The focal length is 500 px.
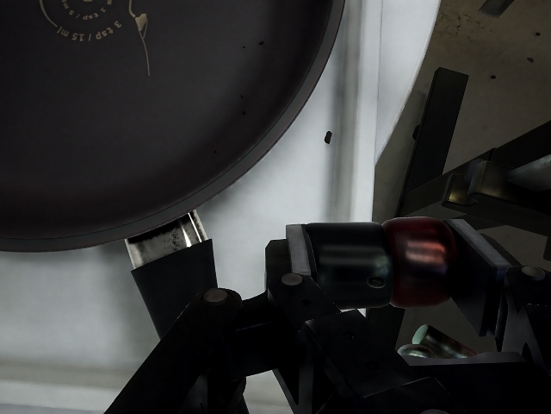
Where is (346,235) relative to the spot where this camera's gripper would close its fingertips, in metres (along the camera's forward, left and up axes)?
(-0.019, 0.011, 0.005)

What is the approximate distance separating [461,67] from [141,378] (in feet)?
3.72

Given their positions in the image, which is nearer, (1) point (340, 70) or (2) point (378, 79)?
(2) point (378, 79)

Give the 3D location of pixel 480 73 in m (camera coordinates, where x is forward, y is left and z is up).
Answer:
(1.083, -0.449, 0.291)

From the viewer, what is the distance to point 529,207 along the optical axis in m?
0.26

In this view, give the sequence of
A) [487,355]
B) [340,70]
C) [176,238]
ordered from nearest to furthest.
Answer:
1. [487,355]
2. [176,238]
3. [340,70]

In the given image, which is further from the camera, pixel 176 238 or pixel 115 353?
pixel 115 353

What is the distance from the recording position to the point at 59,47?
0.30m

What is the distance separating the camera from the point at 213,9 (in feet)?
1.01

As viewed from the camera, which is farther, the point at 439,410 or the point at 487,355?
the point at 487,355

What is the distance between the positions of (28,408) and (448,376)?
0.28m

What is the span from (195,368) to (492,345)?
41.45 inches

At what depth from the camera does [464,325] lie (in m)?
1.01

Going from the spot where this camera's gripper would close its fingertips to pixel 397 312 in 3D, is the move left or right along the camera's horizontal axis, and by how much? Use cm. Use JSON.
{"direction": "right", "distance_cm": 19.7}

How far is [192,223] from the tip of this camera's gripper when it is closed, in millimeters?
112

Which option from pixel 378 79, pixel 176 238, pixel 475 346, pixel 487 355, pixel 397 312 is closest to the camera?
pixel 487 355

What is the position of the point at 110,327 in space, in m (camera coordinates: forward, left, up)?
(0.290, 0.097, -0.070)

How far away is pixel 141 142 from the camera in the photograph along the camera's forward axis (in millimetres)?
299

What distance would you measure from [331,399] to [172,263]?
0.17 meters

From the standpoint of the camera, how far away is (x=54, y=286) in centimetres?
29.3

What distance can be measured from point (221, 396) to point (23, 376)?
20.2 centimetres

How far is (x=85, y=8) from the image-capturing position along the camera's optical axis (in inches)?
12.13

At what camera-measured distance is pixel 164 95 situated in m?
0.30

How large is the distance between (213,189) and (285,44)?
113mm

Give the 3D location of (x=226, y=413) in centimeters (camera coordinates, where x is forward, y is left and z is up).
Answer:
(11.3, 1.1, -4.7)

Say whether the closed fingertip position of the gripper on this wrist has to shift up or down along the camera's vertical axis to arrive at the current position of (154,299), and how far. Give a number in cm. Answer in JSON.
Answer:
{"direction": "down", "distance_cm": 3.1}

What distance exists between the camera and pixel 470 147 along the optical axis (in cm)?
106.2
